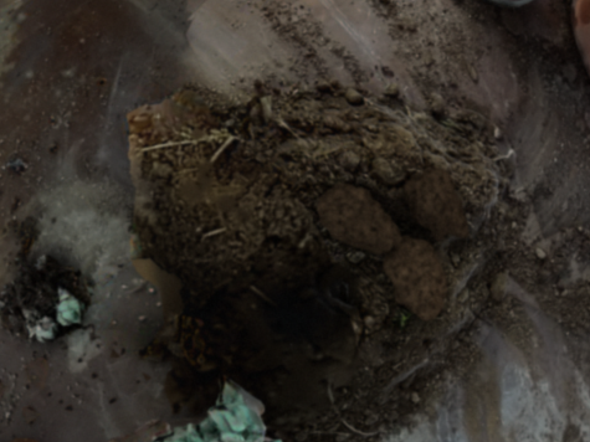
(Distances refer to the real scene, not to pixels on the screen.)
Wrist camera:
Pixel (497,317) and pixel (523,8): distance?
0.237 m
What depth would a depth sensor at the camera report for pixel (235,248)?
0.296 m
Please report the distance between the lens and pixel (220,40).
0.331 m
